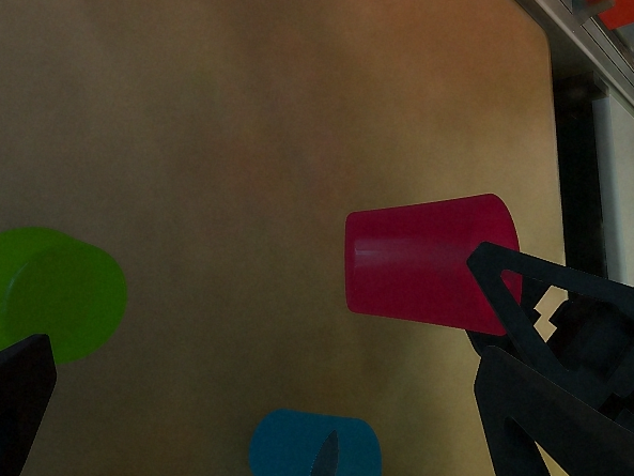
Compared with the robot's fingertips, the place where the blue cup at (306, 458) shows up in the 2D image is lower.
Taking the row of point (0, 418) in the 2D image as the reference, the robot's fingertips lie above it.
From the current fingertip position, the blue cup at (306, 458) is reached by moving 11 mm right, 217 mm down and 130 mm forward.
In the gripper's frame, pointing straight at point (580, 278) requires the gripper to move down.
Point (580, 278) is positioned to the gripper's right.
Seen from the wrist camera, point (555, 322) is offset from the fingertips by 175 mm right.
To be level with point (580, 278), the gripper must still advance 89 mm.
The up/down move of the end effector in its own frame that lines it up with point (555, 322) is 122 mm down.
